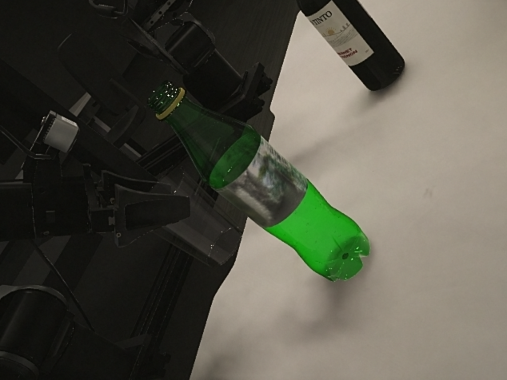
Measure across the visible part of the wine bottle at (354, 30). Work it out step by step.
Real size ≈ 5.9 cm
Endpoints: (333, 49), (371, 17)
Apparent size = sqrt((371 - 333)^2 + (49 - 17)^2) = 50 px
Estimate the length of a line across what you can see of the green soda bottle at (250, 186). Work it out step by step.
Real size ≈ 5.9 cm
Endpoints: (234, 205), (281, 154)
Apparent size = sqrt((281 - 234)^2 + (205 - 154)^2) = 69 px
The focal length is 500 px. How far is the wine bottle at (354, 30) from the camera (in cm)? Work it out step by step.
Depth = focal length * real size / apparent size = 500 * 5.9 / 50 = 59.0 cm
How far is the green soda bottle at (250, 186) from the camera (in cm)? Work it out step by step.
Depth = focal length * real size / apparent size = 500 * 5.9 / 69 = 42.8 cm
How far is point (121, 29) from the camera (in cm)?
57.2
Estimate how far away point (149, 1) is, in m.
0.587
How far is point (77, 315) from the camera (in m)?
0.983
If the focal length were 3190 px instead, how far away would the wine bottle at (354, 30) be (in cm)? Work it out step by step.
Depth = focal length * real size / apparent size = 3190 * 5.9 / 50 = 376.4 cm
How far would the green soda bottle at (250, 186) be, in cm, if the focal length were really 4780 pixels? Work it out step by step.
Depth = focal length * real size / apparent size = 4780 * 5.9 / 69 = 408.7 cm
